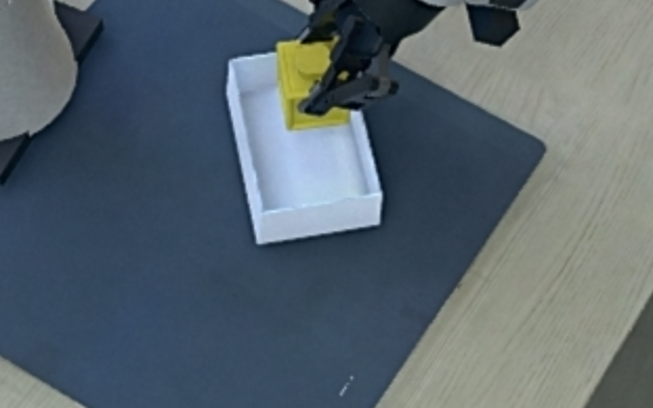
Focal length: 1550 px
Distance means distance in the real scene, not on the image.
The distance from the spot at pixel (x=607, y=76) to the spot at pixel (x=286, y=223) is 0.3 m.
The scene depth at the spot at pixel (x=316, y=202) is 1.3 m.
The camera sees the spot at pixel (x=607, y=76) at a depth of 1.3 m.
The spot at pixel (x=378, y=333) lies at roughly 1.2 m from the camera.
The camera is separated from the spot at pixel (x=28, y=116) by 1.3 m.
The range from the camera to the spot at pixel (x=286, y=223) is 1.2 m.
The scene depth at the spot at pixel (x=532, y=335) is 1.2 m.
